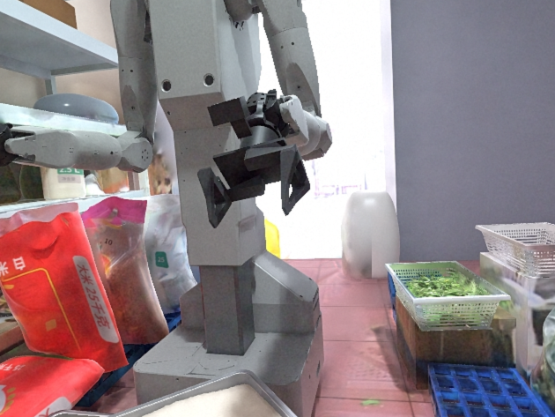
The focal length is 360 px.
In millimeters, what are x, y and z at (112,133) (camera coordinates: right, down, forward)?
(-904, -410, 1975)

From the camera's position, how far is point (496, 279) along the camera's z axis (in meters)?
1.430

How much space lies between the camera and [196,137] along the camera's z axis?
999 millimetres

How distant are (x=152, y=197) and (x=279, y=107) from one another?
1387 millimetres

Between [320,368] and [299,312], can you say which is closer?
[299,312]

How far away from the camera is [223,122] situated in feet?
1.422

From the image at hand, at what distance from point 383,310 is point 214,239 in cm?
125.6

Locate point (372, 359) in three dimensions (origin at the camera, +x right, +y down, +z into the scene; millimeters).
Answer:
(384, 611, 1461)

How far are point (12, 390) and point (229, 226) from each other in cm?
77.8

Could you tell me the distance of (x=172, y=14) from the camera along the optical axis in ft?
2.985

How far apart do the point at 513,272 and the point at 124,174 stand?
77.09 inches

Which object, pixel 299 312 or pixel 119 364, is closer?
pixel 299 312

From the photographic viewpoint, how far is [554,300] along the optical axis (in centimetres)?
120.9

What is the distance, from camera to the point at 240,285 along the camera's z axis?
41.83 inches

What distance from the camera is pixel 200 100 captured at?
0.930 meters

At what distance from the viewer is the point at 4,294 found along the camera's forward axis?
3.688 feet

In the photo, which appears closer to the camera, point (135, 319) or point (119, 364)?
point (119, 364)
